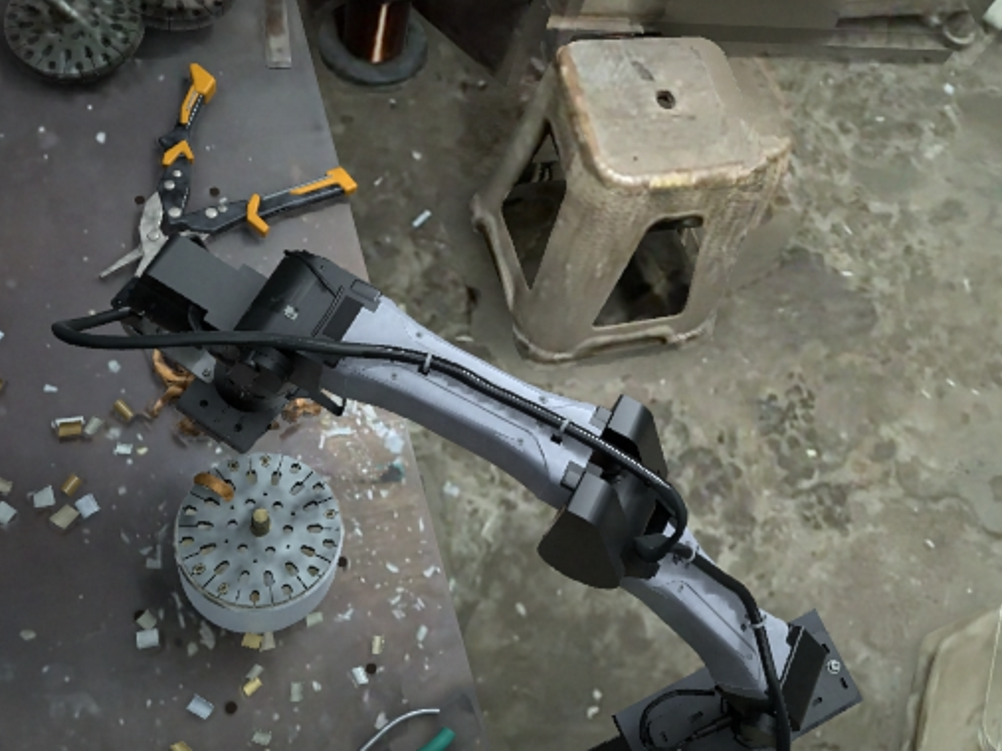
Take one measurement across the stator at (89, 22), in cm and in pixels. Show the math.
True span: about 12.7 cm
Edge pixels: (3, 22), (142, 22)
Apparent span = 142 - 3 = 139 px
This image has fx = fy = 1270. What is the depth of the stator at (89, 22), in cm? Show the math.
Depth = focal length * true span / apparent span = 1270 * 12.7 / 139 = 116.0 cm
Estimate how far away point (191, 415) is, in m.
0.94
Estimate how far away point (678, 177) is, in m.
1.73
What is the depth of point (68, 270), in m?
1.16
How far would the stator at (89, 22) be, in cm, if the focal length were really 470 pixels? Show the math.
Depth = focal length * true span / apparent span = 470 * 12.7 / 139 = 42.9 cm
